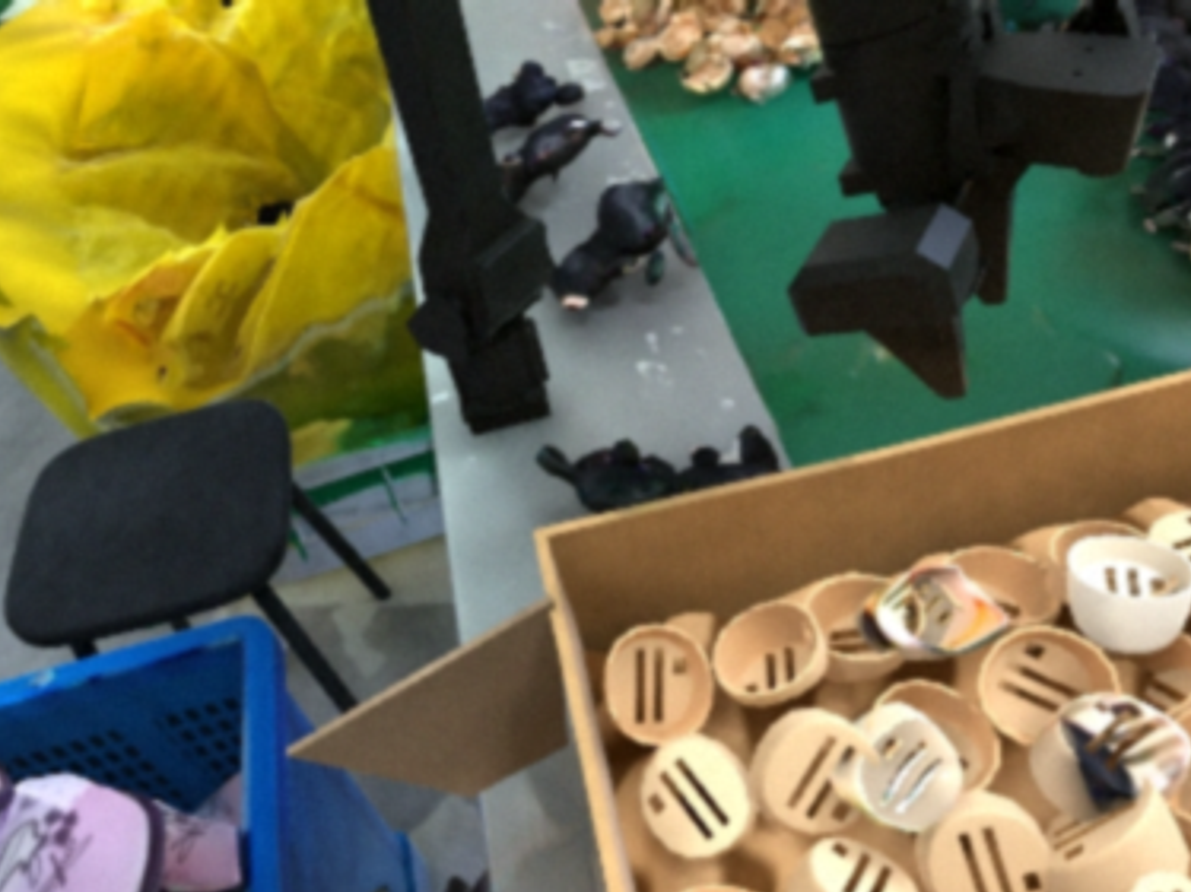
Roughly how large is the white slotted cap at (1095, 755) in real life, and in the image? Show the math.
Actual size ≈ 6.5 cm
Opposite edges: (1032, 772), (1187, 733)
Size in the image = √((1187 - 1032)² + (772 - 733)²) = 160 px
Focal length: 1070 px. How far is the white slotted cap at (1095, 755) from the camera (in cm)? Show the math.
Depth = focal length × actual size / size in the image = 1070 × 6.5 / 160 = 43.5 cm
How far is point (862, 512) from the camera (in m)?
0.56
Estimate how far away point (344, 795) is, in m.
1.10
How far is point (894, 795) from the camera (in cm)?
45.6
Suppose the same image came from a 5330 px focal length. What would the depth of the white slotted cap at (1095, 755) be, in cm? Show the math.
Depth = focal length × actual size / size in the image = 5330 × 6.5 / 160 = 216.5 cm
